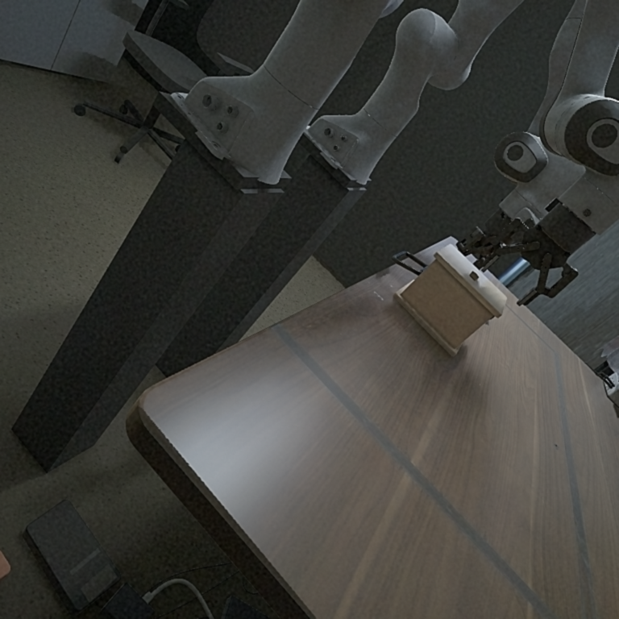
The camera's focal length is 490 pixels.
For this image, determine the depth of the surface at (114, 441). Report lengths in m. 1.344 m.
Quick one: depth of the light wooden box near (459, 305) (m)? 0.841 m.
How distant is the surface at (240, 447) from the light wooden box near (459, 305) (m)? 0.552 m.
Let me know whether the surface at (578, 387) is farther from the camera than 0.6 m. Yes.
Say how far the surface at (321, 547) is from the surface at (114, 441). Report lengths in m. 1.117 m.
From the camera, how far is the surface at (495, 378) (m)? 0.924 m.
